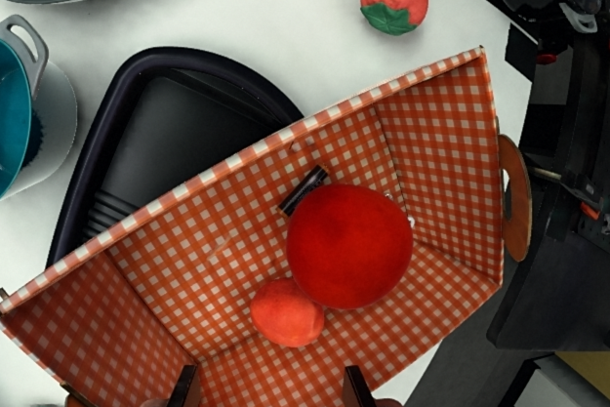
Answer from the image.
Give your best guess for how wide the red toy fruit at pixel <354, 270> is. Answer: Approximately 7.2 cm.
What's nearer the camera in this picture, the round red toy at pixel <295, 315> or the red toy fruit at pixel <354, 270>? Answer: The red toy fruit.
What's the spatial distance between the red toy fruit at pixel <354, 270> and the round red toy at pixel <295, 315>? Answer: Approximately 6.1 cm.
